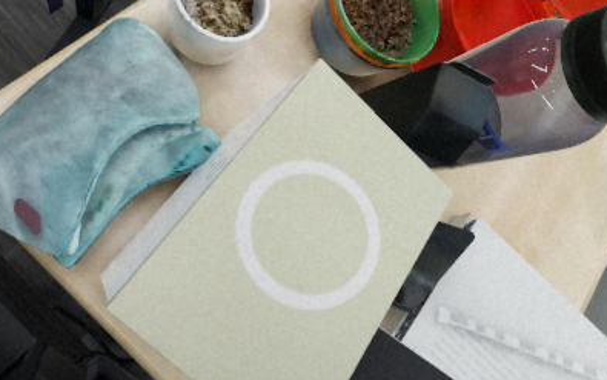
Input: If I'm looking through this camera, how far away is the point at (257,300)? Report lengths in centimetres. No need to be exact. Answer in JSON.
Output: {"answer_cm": 18}
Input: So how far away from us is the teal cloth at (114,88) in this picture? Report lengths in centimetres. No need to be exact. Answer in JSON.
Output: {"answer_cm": 27}
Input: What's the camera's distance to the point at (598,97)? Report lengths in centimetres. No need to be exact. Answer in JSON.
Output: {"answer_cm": 26}
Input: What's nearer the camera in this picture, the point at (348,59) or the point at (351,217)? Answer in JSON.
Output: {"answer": "point at (351,217)"}
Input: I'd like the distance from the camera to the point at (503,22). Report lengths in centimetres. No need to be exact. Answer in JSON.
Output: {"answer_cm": 49}
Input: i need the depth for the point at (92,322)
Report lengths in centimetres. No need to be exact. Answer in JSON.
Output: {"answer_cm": 114}
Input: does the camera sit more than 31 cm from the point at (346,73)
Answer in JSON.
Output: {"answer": true}
